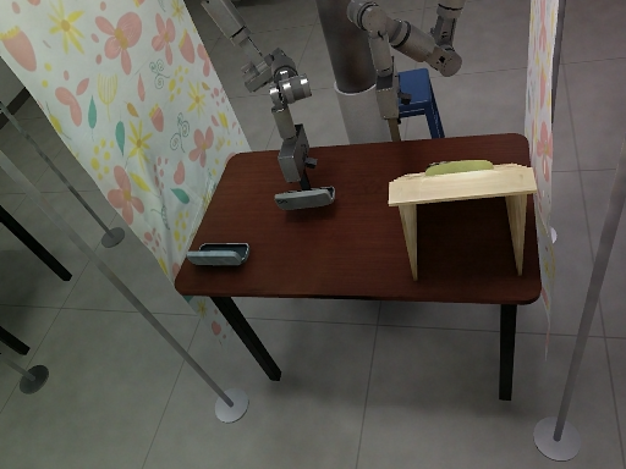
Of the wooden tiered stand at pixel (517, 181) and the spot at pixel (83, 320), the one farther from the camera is the spot at pixel (83, 320).
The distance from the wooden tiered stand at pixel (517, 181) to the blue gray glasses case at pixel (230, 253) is seventy-seven centimetres.
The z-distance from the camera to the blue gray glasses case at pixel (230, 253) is one hundred forty-four centimetres.
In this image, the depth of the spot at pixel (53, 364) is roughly two hundred forty-two centimetres.
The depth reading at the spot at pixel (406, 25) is one hundred twenty-nine centimetres.
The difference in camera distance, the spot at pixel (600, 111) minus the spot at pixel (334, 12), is one hundred eight centimetres.
